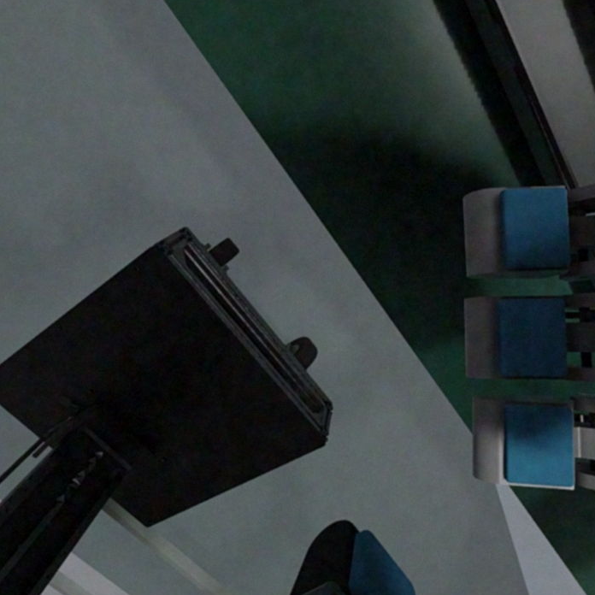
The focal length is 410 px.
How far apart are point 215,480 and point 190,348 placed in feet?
1.16

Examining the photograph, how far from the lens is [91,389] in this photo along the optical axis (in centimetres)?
90.7

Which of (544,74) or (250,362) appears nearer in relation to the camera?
(544,74)

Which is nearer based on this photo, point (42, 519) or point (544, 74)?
point (544, 74)

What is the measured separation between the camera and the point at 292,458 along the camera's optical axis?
879mm

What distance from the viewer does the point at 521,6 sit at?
0.20m

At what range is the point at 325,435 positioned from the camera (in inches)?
33.94

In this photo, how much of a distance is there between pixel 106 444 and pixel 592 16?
3.248 ft

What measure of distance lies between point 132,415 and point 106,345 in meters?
0.17

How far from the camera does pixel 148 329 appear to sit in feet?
2.65

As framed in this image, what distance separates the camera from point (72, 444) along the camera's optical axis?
844 millimetres

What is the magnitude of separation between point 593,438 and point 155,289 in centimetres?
74.1

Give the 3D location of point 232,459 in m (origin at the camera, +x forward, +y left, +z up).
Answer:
(0.911, 0.141, -0.361)

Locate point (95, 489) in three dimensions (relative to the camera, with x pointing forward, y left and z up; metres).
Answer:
(0.868, 0.406, -0.394)

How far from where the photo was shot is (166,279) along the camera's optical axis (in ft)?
2.48

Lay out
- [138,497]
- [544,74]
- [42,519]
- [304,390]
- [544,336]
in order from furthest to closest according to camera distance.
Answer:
1. [138,497]
2. [304,390]
3. [42,519]
4. [544,74]
5. [544,336]

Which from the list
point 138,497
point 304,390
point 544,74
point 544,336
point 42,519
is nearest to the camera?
point 544,336

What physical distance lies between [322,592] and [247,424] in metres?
0.82

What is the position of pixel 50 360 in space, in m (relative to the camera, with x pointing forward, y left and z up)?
(0.883, 0.494, -0.131)

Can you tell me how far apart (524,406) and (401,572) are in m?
0.06

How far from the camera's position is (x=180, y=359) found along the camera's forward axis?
823mm

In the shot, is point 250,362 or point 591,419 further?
point 250,362

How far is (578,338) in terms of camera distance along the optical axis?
114 mm
